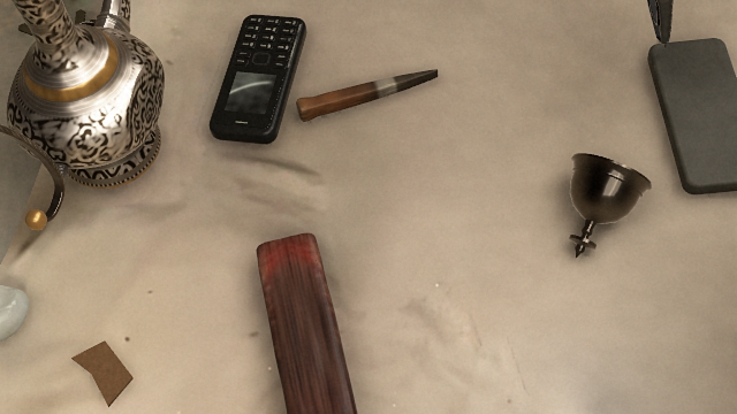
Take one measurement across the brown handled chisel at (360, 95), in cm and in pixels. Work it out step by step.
Physical size ≈ 10.1 cm
Endpoints: (297, 111), (431, 79)
Size in pixels = √((431 - 297)² + (111 - 79)²) = 138 px
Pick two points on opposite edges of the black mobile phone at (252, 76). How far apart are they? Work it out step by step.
Physical size ≈ 5.0 cm
Endpoints: (227, 69), (291, 88)
Size in pixels = √((291 - 227)² + (88 - 69)²) = 67 px
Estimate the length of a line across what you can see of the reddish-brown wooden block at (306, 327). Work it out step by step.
Physical size ≈ 4.0 cm
Endpoints: (271, 336), (337, 321)
Size in pixels = √((337 - 271)² + (336 - 321)²) = 68 px
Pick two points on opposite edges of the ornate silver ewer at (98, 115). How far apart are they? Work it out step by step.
Physical size ≈ 9.6 cm
Endpoints: (6, 115), (158, 115)
Size in pixels = 158 - 6 = 152 px
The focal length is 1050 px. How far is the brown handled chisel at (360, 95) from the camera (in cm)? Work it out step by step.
Distance = focal length · physical size / size in pixels = 1050 · 10.1 / 138 = 76.8 cm
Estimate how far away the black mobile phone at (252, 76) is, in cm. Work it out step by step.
Distance = focal length · physical size / size in pixels = 1050 · 5.0 / 67 = 78.4 cm
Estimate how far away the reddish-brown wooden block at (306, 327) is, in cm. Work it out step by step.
Distance = focal length · physical size / size in pixels = 1050 · 4.0 / 68 = 61.8 cm
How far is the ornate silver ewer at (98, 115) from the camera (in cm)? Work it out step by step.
Distance = focal length · physical size / size in pixels = 1050 · 9.6 / 152 = 66.3 cm
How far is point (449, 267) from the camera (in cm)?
67.8
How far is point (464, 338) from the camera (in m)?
0.65
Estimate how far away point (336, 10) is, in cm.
81.1
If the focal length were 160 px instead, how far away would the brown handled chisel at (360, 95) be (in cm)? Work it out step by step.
Distance = focal length · physical size / size in pixels = 160 · 10.1 / 138 = 11.7 cm
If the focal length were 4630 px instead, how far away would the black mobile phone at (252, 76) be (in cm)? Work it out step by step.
Distance = focal length · physical size / size in pixels = 4630 · 5.0 / 67 = 345.5 cm
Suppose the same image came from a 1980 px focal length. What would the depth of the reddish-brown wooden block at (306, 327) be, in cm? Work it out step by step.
Distance = focal length · physical size / size in pixels = 1980 · 4.0 / 68 = 116.5 cm
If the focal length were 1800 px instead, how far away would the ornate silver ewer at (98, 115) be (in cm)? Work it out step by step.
Distance = focal length · physical size / size in pixels = 1800 · 9.6 / 152 = 113.7 cm
